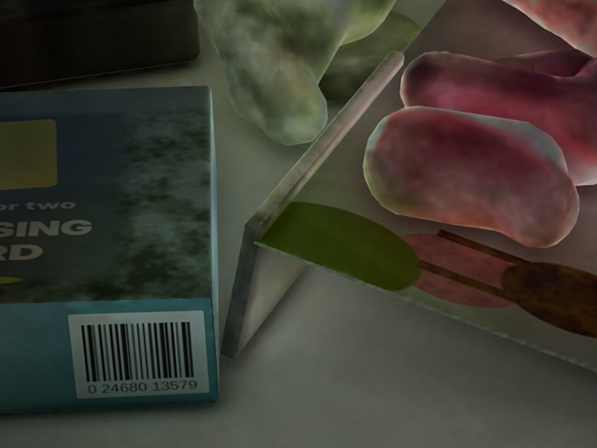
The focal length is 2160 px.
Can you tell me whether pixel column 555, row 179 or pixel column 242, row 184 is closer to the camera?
Pixel column 555, row 179
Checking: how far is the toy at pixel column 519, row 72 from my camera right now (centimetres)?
47.7 centimeters
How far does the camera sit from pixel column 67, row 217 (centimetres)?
46.4 centimeters
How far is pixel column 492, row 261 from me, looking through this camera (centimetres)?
45.2 centimeters
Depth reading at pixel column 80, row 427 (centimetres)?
44.2 centimeters
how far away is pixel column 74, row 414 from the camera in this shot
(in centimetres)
44.6 centimeters
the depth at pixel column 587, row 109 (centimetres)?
46.9 centimeters
